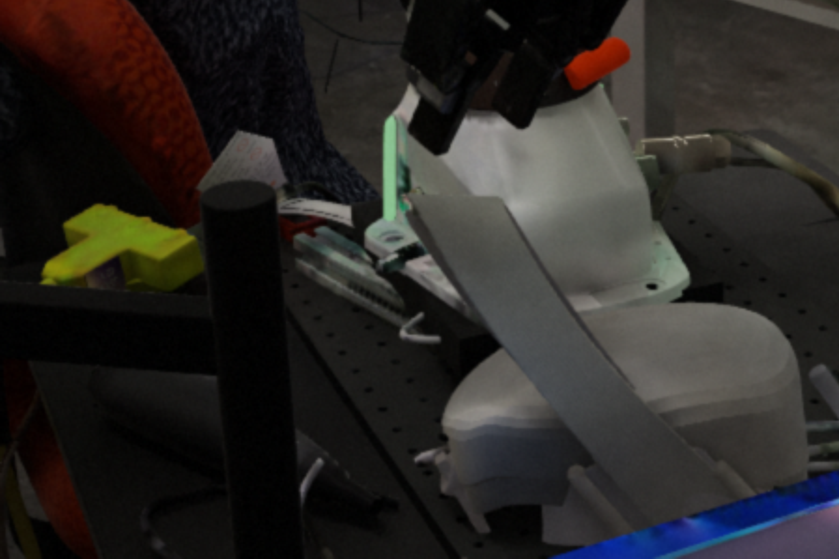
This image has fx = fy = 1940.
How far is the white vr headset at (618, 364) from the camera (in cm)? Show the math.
True size ~ 17.0 cm
Endpoints: (472, 371), (795, 356)
Size in pixels = sqrt((795 - 472)**2 + (371 - 356)**2) = 323 px
Depth = focal length * true size / size in pixels = 1940 * 17.0 / 323 = 102.1 cm
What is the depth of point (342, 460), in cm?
109.0
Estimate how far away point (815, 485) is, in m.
0.893
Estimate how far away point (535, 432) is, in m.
0.961
